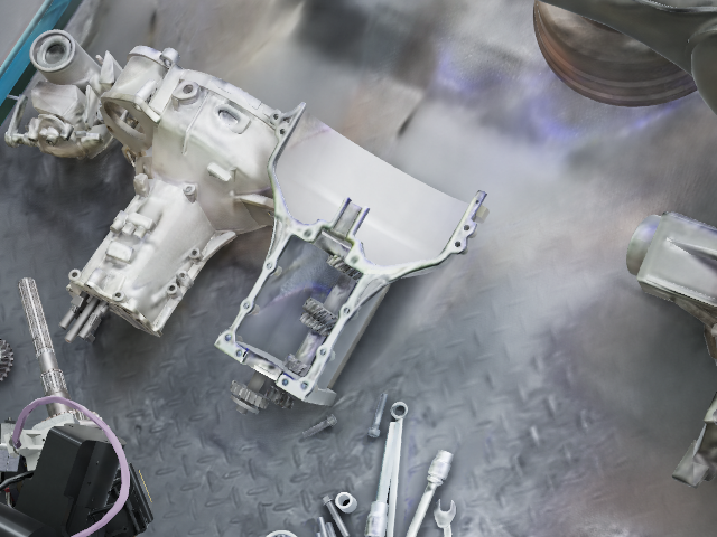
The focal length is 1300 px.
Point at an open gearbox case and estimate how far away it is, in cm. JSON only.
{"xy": [354, 196], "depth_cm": 159.3}
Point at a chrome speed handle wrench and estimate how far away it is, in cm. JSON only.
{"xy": [443, 467], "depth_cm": 144.5}
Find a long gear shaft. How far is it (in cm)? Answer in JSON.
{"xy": [38, 336], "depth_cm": 137.4}
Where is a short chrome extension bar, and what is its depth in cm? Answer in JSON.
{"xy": [381, 518], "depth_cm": 144.7}
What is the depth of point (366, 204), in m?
1.593
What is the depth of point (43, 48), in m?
1.703
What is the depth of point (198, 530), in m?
1.531
